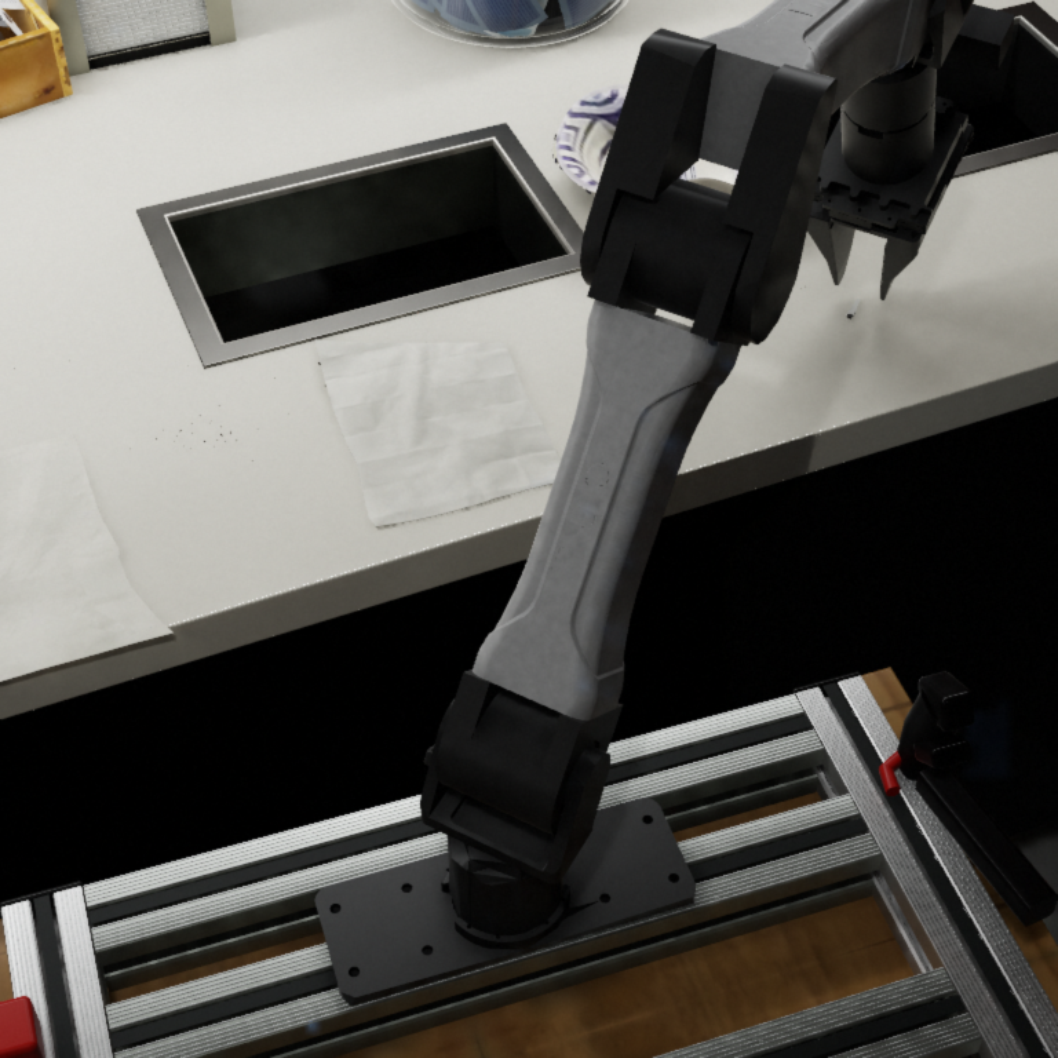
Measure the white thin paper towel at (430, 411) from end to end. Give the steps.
Actual size ≈ 12.2 cm
Endpoints: (343, 437), (521, 386)
Size in the image = √((521 - 343)² + (437 - 386)²) = 185 px
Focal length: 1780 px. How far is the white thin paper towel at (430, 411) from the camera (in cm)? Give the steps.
Distance from the camera = focal length · actual size / size in the image = 1780 · 12.2 / 185 = 117.4 cm
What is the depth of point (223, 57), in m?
1.428
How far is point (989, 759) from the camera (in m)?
1.670
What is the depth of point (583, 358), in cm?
118.0
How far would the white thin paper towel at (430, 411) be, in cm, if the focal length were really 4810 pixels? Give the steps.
Distance from the camera = focal length · actual size / size in the image = 4810 · 12.2 / 185 = 317.2 cm
